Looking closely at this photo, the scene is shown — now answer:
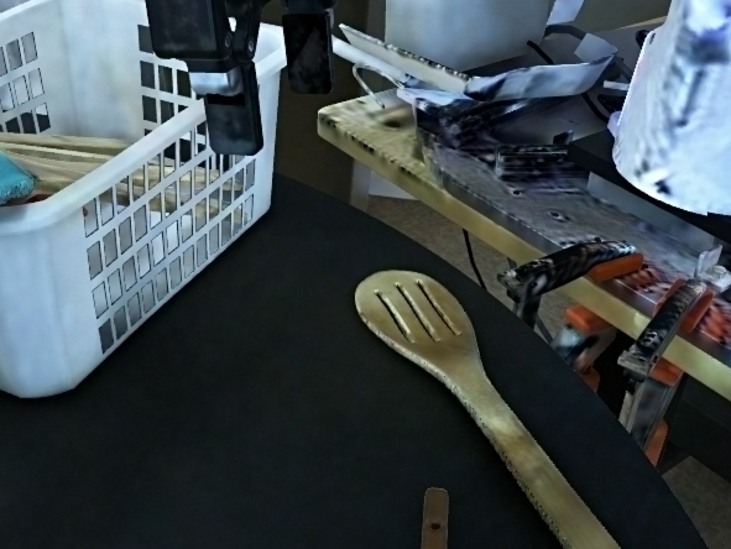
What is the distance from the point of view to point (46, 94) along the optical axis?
63.2cm

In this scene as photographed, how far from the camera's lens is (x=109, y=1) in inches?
24.81

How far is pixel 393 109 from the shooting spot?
0.844 metres

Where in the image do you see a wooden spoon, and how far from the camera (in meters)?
(439, 510), 0.377 meters

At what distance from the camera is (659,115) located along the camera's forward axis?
0.627 meters

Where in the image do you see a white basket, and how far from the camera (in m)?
[56,306], 0.435 m

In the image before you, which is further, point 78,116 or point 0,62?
point 0,62

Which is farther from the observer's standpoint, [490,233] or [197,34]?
[490,233]

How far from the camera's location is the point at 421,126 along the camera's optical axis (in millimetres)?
785

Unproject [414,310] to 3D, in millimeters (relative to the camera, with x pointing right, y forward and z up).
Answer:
(29, 539, -21)

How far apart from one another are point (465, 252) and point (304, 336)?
1519 millimetres

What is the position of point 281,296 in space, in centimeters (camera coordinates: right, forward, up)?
(-5.1, 55.0, -1.3)

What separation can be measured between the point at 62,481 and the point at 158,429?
0.171 ft

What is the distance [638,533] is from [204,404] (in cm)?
21.8

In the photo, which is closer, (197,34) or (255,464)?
(197,34)

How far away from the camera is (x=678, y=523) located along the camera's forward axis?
1.371 ft

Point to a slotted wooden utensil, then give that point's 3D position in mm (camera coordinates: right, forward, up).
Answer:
(579, 523), at (94, 405, -110)

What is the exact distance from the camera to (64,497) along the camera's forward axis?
41.3cm

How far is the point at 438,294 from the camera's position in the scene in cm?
55.1

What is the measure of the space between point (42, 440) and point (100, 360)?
0.058 metres
